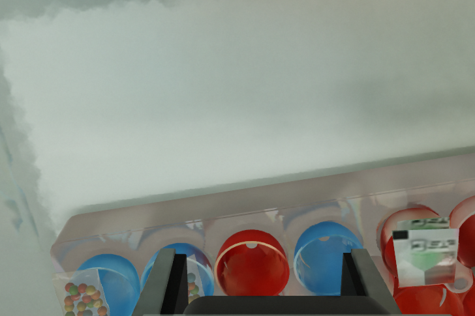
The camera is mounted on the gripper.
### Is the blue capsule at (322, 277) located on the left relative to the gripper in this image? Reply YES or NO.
NO

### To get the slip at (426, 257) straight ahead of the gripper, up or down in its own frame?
down

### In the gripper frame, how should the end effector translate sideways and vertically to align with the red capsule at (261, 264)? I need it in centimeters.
right: 0.2 centimeters and down: 4.0 centimeters

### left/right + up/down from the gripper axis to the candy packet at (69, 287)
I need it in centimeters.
left: 7.4 centimeters and down: 3.7 centimeters

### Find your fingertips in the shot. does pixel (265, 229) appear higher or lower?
higher

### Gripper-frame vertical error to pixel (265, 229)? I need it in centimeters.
down: 1.9 centimeters

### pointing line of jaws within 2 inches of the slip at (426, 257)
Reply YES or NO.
NO

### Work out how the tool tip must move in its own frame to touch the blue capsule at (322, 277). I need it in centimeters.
right: 2.7 centimeters, down: 4.1 centimeters and forward: 6.7 centimeters

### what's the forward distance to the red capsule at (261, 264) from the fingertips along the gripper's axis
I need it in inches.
approx. 2.9 inches

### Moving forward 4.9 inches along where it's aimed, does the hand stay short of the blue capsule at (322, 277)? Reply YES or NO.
NO

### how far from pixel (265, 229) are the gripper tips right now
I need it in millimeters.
approx. 71 millimeters

